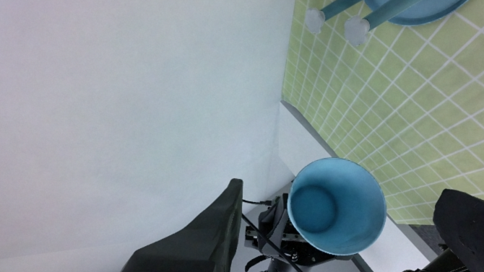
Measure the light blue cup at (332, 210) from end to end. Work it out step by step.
Physical size ≈ 7.7 cm
Edge pixels: (304, 239), (370, 173)
Apparent size = √((370 - 304)² + (239 - 173)²) = 93 px
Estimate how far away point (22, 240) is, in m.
0.637
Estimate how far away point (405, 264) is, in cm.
80.9
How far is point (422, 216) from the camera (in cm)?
56.7
